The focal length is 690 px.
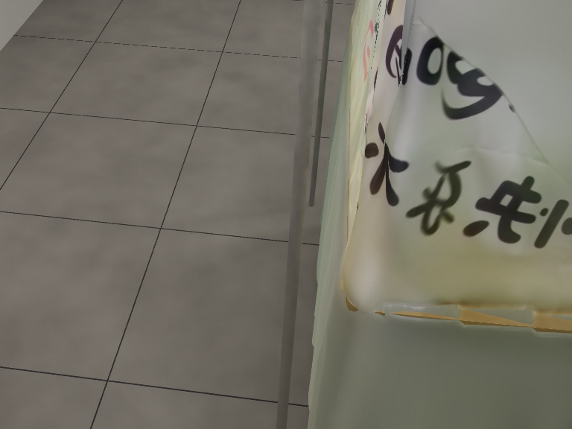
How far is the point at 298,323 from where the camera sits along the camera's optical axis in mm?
1991

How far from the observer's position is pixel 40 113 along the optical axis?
2729mm

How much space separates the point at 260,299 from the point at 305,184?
1.250 meters

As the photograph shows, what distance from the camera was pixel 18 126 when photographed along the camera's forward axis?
265.8 centimetres

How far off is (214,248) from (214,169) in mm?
409

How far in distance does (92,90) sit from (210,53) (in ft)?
1.908

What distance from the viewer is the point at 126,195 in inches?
93.60

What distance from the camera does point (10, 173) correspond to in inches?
95.96

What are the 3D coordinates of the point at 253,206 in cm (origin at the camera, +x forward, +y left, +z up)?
(236.4, 11.1, 2.7)

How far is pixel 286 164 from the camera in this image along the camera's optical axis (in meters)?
2.546

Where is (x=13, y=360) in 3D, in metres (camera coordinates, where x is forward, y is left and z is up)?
(1.844, 0.740, -0.397)

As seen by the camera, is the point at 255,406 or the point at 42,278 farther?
the point at 42,278

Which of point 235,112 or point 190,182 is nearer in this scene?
point 190,182

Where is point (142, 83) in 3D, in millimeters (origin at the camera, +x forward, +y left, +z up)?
(2926, 611, 558)

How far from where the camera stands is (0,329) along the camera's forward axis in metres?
1.920

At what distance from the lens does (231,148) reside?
260.7cm

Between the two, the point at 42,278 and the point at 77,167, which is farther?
the point at 77,167

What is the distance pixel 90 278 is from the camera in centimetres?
208.2

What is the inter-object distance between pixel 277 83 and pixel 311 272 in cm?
111.2

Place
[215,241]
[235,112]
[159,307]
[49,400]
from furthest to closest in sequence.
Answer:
[235,112]
[215,241]
[159,307]
[49,400]

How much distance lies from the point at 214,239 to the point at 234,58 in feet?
3.877

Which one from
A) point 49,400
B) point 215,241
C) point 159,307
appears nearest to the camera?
point 49,400

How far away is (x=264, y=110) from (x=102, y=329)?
122.6cm
